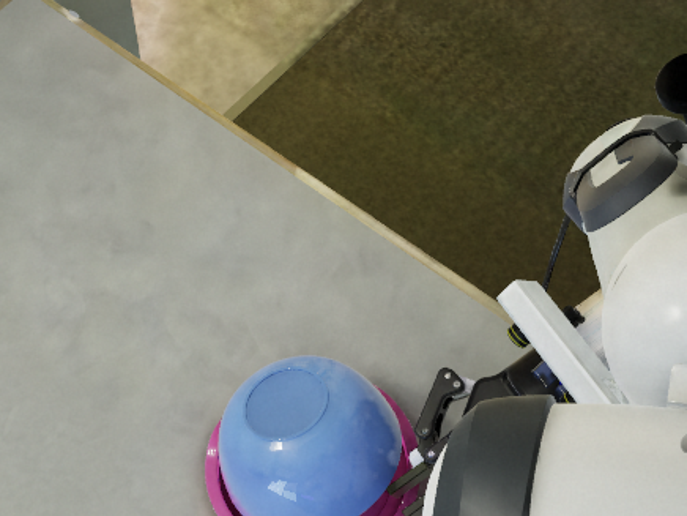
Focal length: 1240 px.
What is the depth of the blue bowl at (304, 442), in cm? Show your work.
True size ≈ 14.2 cm
Edges: (225, 485), (387, 404)
Apparent size = √((387 − 225)² + (485 − 404)²) = 181 px
Depth = focal length × true size / apparent size = 1240 × 14.2 / 181 = 97.3 cm
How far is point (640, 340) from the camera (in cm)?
51.8
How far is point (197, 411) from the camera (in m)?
1.055
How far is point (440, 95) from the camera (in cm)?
215.5
